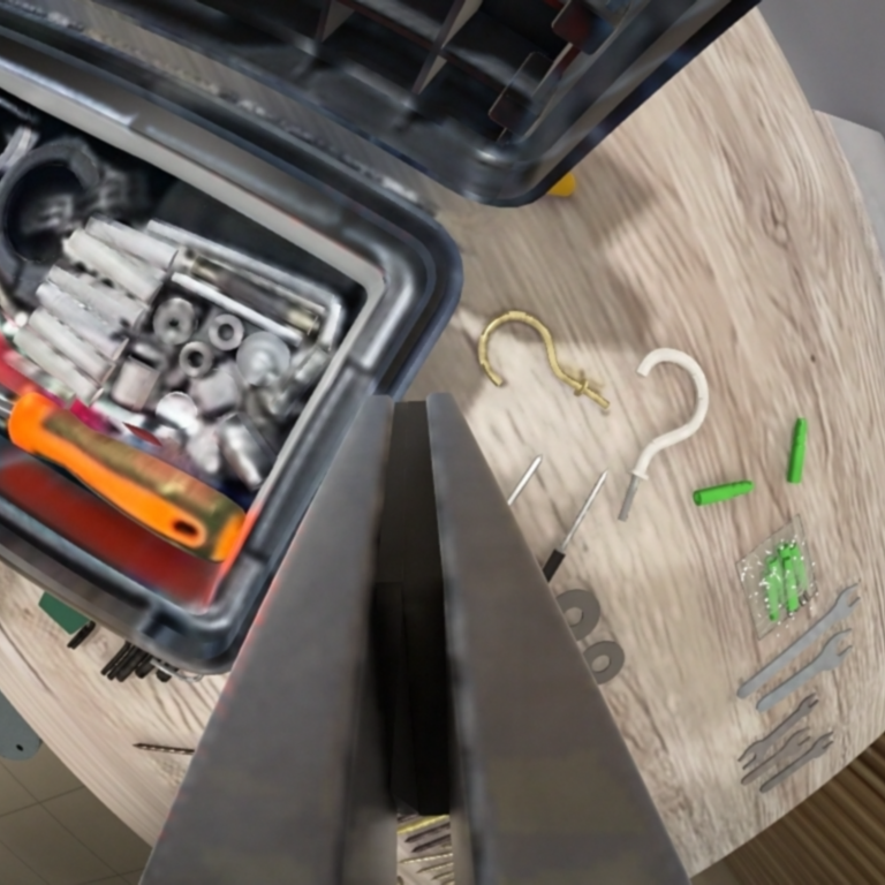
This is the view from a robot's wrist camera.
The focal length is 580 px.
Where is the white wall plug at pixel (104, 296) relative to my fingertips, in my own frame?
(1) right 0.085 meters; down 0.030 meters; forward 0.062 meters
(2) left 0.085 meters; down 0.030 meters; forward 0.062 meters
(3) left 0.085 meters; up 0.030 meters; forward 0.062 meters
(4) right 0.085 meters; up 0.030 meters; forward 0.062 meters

(3)

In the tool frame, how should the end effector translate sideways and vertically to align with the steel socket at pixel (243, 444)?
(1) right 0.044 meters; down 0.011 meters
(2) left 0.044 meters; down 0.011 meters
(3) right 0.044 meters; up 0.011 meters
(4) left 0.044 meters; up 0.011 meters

(2)

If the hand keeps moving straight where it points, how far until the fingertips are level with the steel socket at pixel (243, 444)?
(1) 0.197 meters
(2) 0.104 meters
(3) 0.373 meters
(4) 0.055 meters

(4)

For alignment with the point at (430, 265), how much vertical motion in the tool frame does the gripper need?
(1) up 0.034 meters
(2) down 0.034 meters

(1)

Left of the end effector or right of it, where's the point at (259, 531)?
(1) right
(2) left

(2)

